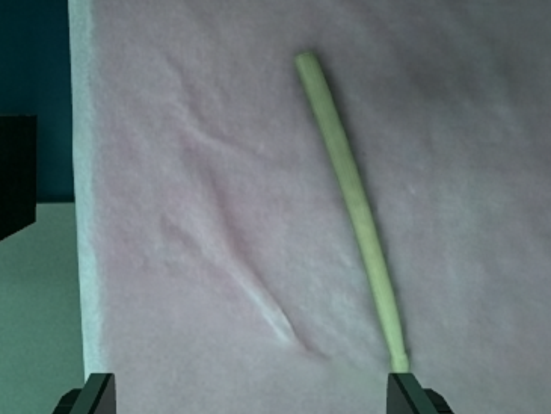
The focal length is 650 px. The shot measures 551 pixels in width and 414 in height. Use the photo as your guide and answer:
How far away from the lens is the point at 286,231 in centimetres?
46.9

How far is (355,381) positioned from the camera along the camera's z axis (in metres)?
0.489

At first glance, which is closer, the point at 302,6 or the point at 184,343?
the point at 302,6

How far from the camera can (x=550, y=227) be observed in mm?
477

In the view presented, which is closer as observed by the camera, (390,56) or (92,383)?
(92,383)

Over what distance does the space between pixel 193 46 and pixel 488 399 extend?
33.7cm

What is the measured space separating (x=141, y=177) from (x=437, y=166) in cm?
21.0

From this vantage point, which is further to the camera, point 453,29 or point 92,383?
point 453,29

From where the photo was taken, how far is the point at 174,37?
1.461 ft

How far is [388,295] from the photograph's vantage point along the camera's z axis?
46.4 centimetres

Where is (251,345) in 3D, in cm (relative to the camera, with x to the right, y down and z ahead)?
(-1.8, 10.2, 48.1)

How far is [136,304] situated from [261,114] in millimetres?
166

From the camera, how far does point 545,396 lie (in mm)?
497

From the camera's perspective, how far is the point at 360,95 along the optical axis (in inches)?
18.00

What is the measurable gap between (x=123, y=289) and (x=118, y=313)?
0.019m

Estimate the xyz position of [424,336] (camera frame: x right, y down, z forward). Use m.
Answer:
(0.110, 0.095, 0.486)

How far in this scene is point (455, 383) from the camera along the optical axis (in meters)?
0.492
